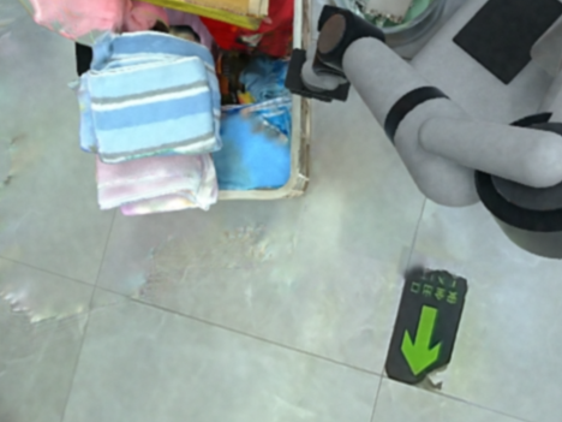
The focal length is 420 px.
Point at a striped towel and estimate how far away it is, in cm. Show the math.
Position in the image: (193, 129)
Opposite edges: (93, 119), (212, 102)
Size in pixels = √((212 - 93)² + (119 - 102)²) = 120 px
True size ≈ 18.3 cm
Distance from the camera = focal length × true size / size in pixels = 420 × 18.3 / 120 = 64.0 cm
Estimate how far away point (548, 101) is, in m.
0.292
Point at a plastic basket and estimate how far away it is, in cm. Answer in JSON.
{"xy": [297, 164], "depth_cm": 78.9}
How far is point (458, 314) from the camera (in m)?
1.030
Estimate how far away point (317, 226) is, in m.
1.087
